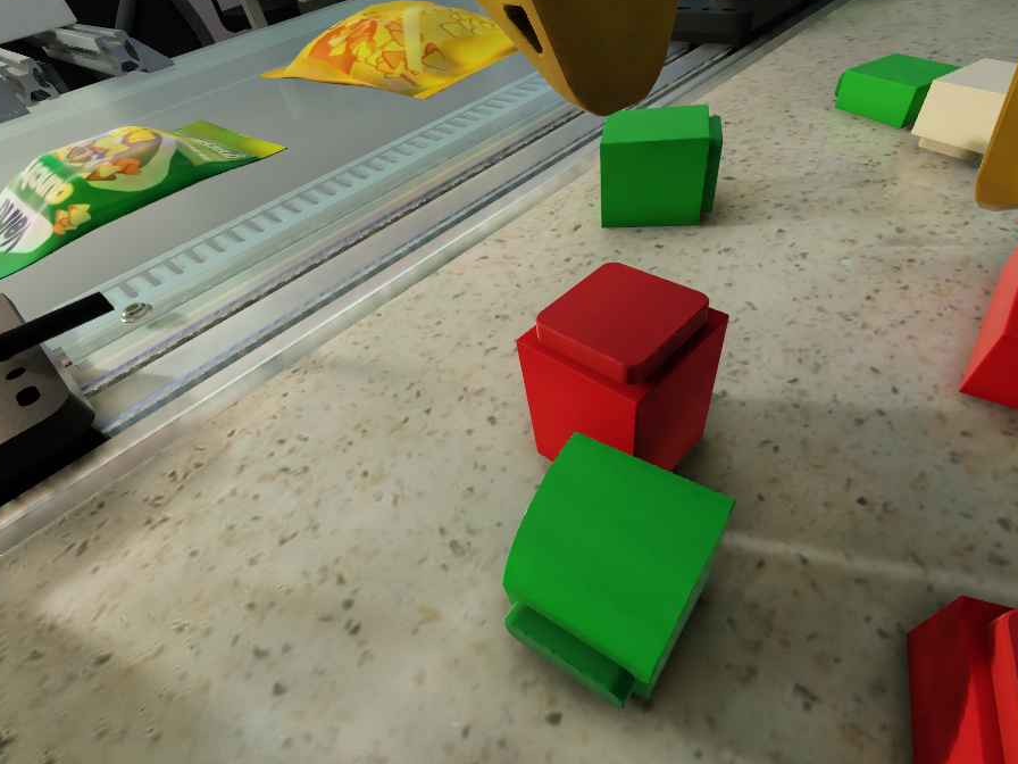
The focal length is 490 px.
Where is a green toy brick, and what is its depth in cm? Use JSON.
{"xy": [672, 171], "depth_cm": 18.0}
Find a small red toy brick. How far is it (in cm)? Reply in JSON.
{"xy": [619, 332], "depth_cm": 9.3}
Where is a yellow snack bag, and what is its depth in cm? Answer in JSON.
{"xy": [453, 39], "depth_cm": 35.3}
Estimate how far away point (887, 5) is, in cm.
34.1
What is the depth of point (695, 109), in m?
0.186
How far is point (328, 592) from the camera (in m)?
0.116
